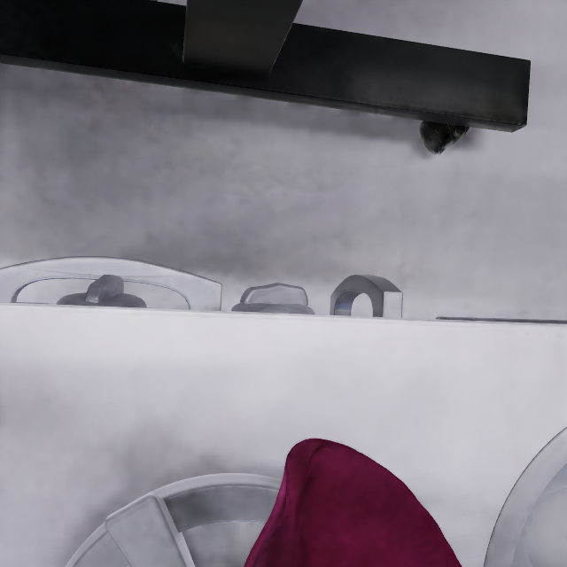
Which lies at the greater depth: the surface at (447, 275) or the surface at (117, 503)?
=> The surface at (447, 275) is further away.
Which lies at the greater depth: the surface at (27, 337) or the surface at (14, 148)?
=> The surface at (14, 148) is further away.
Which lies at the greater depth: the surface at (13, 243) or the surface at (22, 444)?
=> The surface at (13, 243) is further away.
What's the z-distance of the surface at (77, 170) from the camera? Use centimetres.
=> About 64.4 centimetres.
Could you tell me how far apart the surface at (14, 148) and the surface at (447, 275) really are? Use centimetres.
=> Somewhere around 47.0 centimetres.
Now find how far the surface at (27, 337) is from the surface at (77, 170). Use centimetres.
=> I get 45.8 centimetres.
